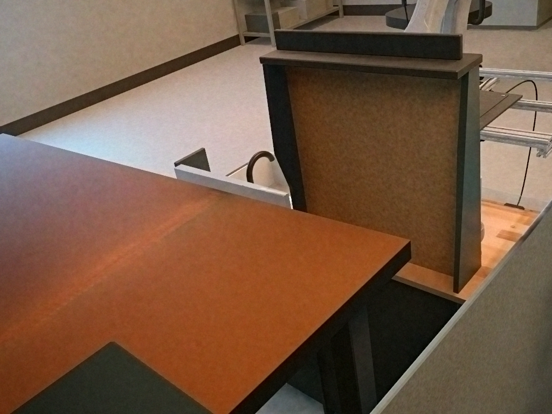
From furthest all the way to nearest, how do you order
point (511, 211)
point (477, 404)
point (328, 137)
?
1. point (511, 211)
2. point (328, 137)
3. point (477, 404)

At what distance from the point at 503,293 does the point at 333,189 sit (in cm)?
41.2

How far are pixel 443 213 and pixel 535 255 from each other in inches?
6.89

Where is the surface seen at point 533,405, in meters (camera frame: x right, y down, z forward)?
(0.427, 0.329, 0.899)

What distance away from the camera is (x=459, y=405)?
62.7 cm

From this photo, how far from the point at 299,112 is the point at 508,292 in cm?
47.5

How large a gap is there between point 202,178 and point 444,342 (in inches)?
29.63

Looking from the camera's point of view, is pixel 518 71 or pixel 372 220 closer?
pixel 372 220

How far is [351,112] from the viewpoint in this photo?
884 millimetres

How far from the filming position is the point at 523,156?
2.34m

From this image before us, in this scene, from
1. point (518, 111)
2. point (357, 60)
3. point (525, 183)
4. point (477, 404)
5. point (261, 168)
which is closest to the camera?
point (477, 404)

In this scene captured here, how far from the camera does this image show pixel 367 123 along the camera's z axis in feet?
2.86

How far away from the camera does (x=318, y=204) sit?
3.436 feet

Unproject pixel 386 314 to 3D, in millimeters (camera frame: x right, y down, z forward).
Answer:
(205, 198, 1007)

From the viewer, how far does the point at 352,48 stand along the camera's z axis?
0.82m

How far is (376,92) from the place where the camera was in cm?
83.1

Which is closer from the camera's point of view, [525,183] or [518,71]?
[518,71]

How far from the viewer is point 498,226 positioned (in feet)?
3.29

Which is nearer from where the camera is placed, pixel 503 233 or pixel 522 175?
pixel 503 233

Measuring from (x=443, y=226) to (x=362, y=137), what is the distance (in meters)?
0.19

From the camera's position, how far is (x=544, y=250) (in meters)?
0.73

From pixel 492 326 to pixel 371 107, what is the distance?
1.238ft

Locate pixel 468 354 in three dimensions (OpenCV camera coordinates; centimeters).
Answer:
(21.6, 16.5, 60.9)
